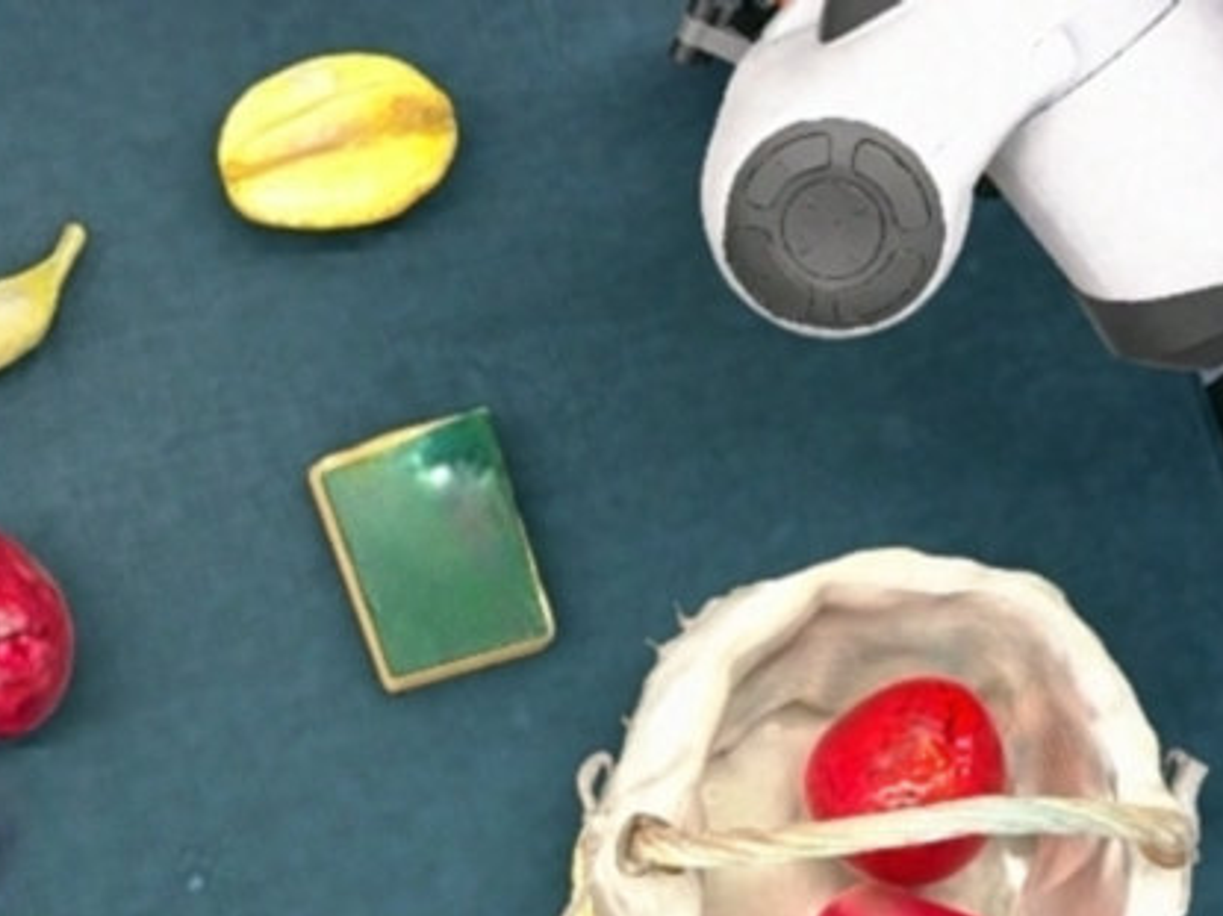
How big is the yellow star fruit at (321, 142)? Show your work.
True size ≈ 9.7 cm
Endpoints: (218, 153), (456, 129)
Apparent size = √((456 − 218)² + (153 − 129)²) = 239 px
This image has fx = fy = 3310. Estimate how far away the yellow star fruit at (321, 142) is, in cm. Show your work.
Depth = focal length × true size / apparent size = 3310 × 9.7 / 239 = 134.3 cm
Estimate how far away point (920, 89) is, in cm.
101.4
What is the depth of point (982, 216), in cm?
138.0
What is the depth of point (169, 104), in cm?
134.2
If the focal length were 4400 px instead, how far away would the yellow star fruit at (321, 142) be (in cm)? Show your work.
Depth = focal length × true size / apparent size = 4400 × 9.7 / 239 = 178.6 cm
